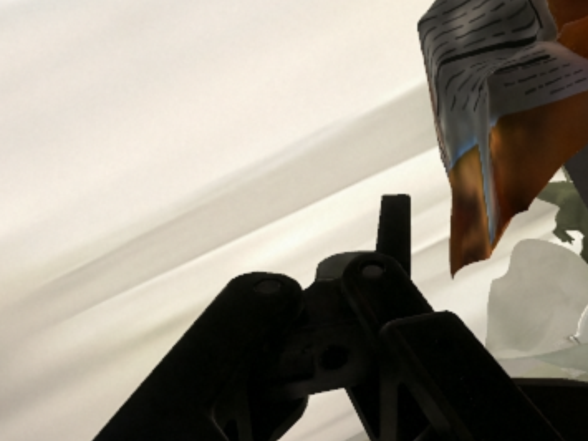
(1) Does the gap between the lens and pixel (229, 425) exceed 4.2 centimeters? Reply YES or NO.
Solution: YES
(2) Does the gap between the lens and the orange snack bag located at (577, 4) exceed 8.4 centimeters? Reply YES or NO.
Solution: YES
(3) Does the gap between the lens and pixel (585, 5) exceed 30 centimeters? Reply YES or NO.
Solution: NO
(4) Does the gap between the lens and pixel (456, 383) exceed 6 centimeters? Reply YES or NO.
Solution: YES
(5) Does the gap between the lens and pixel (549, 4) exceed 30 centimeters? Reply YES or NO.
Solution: NO
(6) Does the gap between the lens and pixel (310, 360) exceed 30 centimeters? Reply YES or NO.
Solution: NO
